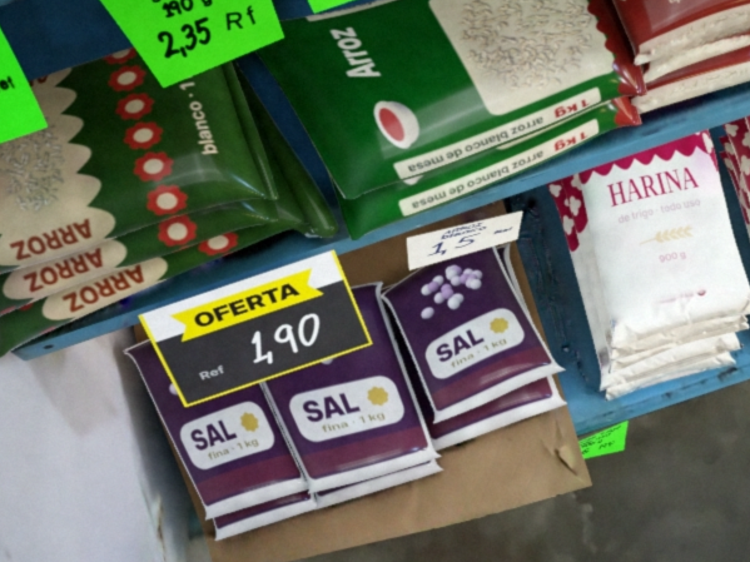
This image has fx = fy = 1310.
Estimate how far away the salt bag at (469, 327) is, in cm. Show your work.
Physical span ≈ 12.0 cm
Edges: (410, 353), (523, 305)
Span in pixels = √((523 − 410)² + (353 − 305)²) = 123 px
Distance = focal length × physical span ÷ span in pixels = 1310 × 12.0 ÷ 123 = 127.8 cm
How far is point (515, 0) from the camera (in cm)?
94.4
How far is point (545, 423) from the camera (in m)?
1.332
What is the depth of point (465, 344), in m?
1.273
